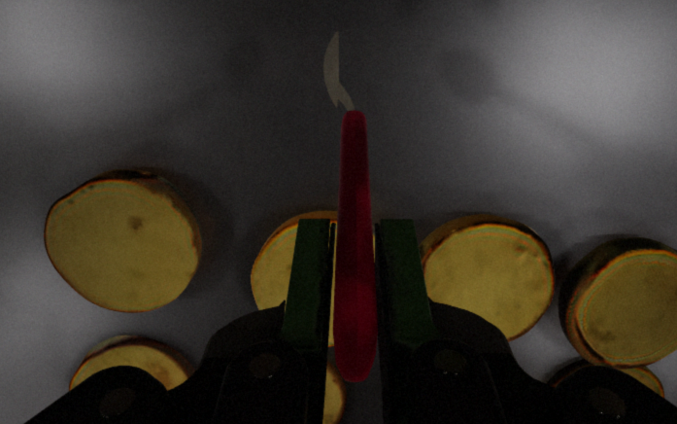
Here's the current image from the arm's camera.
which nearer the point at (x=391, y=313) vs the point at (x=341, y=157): point at (x=391, y=313)
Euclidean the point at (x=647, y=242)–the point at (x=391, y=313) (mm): 294
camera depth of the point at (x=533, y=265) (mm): 294
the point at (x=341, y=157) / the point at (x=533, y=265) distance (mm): 213
